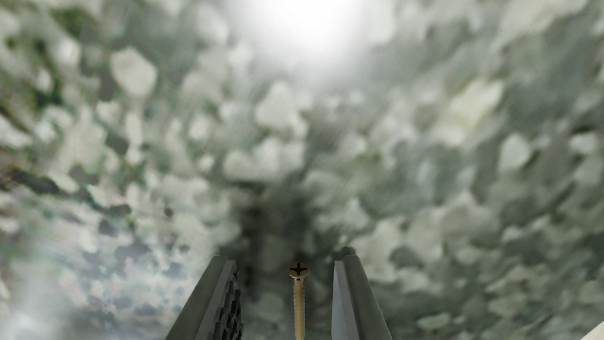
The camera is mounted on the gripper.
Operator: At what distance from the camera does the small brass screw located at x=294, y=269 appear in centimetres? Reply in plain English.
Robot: From where the picture was taken, the small brass screw located at x=294, y=269 is about 7.6 cm away.
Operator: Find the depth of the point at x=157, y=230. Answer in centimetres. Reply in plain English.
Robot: In this image, the depth of the point at x=157, y=230 is roughly 7.7 cm.
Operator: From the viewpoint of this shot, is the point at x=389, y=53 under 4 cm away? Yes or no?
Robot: No.
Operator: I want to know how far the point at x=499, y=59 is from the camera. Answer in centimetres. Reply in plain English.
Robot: The point at x=499, y=59 lies at roughly 6.3 cm from the camera.
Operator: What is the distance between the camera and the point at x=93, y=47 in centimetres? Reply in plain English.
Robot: The distance from the camera to the point at x=93, y=47 is 6.2 cm.
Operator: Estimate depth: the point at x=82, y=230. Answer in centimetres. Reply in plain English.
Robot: By my estimate, the point at x=82, y=230 is 7.7 cm from the camera.
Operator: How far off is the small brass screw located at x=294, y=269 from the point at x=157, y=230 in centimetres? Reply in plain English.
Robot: The 3D distance between the point at x=157, y=230 and the small brass screw located at x=294, y=269 comes to 4.0 cm.
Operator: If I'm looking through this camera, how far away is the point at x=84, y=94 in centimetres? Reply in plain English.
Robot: Relative to the camera, the point at x=84, y=94 sits at a depth of 6.6 cm.
